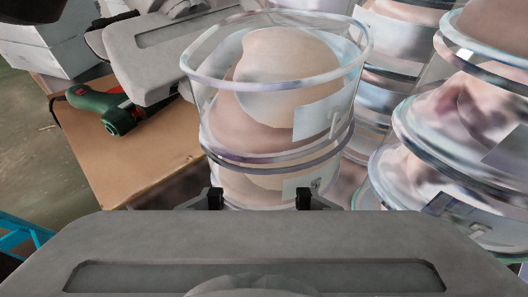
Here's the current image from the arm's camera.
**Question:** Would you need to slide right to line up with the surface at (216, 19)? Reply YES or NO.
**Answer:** NO

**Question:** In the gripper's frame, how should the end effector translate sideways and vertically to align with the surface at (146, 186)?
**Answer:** Go 0.143 m left and 0.039 m down.

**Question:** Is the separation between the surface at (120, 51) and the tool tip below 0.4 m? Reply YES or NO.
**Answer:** YES

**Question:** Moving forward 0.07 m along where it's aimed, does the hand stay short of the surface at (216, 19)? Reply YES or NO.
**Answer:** YES

